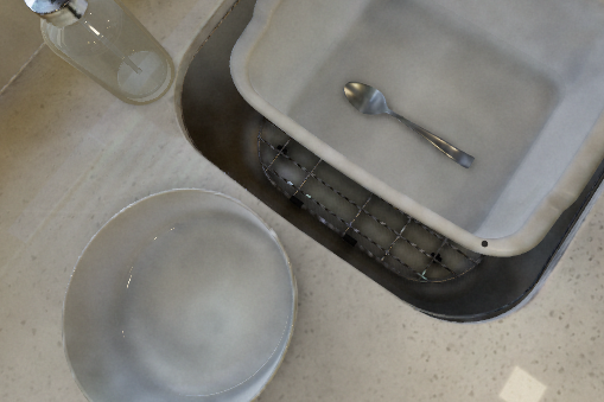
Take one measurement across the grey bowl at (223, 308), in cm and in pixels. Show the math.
Actual span ≈ 17.8 cm
Edge pixels: (65, 294), (297, 294)
Span in the image = 297 − 65 = 232 px
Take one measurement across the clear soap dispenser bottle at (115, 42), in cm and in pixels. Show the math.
Actual span ≈ 6.3 cm
Edge pixels: (84, 74), (138, 20)
Span in the image = √((138 − 84)² + (74 − 20)²) = 76 px
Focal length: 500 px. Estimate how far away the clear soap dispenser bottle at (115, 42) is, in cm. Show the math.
Distance = focal length × actual span / span in the image = 500 × 6.3 / 76 = 41.4 cm
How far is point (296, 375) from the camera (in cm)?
41.7
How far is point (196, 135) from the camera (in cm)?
54.3
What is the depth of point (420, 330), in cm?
42.1
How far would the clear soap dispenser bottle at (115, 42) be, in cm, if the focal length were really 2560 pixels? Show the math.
Distance = focal length × actual span / span in the image = 2560 × 6.3 / 76 = 212.2 cm
